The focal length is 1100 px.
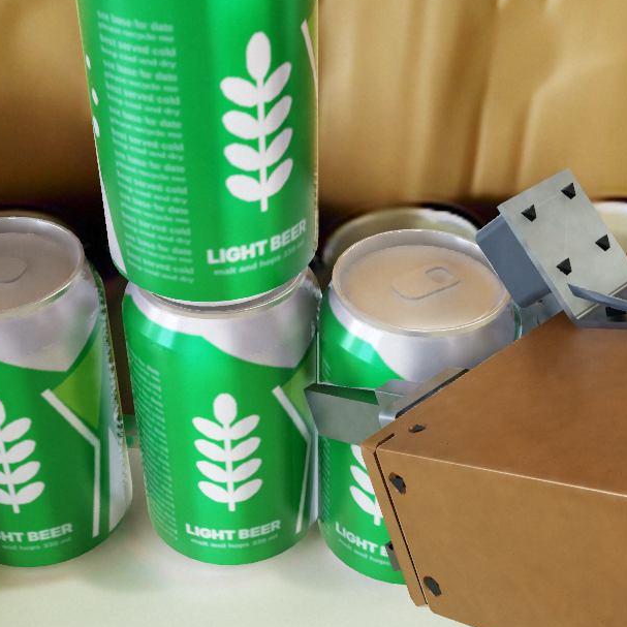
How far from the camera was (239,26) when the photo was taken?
10.39 inches

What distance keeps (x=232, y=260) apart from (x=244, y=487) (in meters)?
0.087

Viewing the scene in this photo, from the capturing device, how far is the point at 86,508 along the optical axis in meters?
0.370

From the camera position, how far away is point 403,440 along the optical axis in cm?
24.2

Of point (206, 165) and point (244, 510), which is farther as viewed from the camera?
point (244, 510)

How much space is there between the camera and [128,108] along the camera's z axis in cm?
28.0

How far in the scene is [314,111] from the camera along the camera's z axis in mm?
301

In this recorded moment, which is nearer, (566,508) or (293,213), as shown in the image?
(566,508)

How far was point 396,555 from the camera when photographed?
0.256m

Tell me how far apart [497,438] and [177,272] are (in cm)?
11.5

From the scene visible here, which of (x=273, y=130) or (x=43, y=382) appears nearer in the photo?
(x=273, y=130)

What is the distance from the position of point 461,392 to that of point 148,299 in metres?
0.110

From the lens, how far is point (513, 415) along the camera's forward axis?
235mm

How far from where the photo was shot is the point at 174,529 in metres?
0.375

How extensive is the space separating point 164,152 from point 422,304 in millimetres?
91

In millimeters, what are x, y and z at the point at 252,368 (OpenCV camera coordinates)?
(-18, 16, 326)

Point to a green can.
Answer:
(29, 293)

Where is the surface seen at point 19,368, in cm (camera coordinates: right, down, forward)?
(-8.7, 1.6, 32.5)
